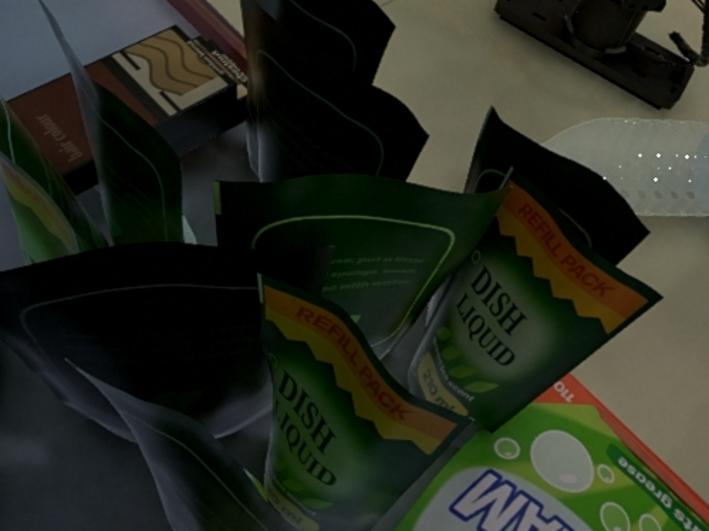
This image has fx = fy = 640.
Query: Pick the nearer of the green refill pouch at pixel (x=307, y=342) and the point at (x=131, y=203).
A) the point at (x=131, y=203)
B) the green refill pouch at pixel (x=307, y=342)
Result: B) the green refill pouch at pixel (x=307, y=342)
Query: Kindly provide the distance between the green refill pouch at pixel (x=307, y=342) and the point at (x=131, y=203).
A) 13.8 centimeters
B) 9.3 centimeters
Result: B) 9.3 centimeters
Query: camera distance: the point at (x=451, y=371) less than the point at (x=500, y=128)?
A) Yes
B) No
Result: B) No
Query: how far apart the point at (x=500, y=128) and the point at (x=614, y=84)
A) 45.4 centimeters
B) 403.9 centimeters
C) 194.9 centimeters
D) 94.1 centimeters
Result: A) 45.4 centimeters
Query: How much farther from the viewer is the point at (x=614, y=84) than the point at (x=446, y=291)?
A) 193.0 centimeters
B) 106.8 centimeters
C) 32.7 centimeters
D) 59.0 centimeters
Result: C) 32.7 centimeters
Query: What distance separates the point at (x=490, y=244) from the camera?
A) 12.4 centimeters
B) 22.7 centimeters
Result: B) 22.7 centimeters
Query: Let me know whether the point at (x=220, y=4) is farther from the camera than 40 centimeters.
A) No
B) Yes
Result: B) Yes
Query: Distance between the point at (x=220, y=4) and the point at (x=446, y=291) please
A) 86.3 centimeters
B) 42.1 centimeters
C) 176.9 centimeters
D) 362.5 centimeters
Result: B) 42.1 centimeters
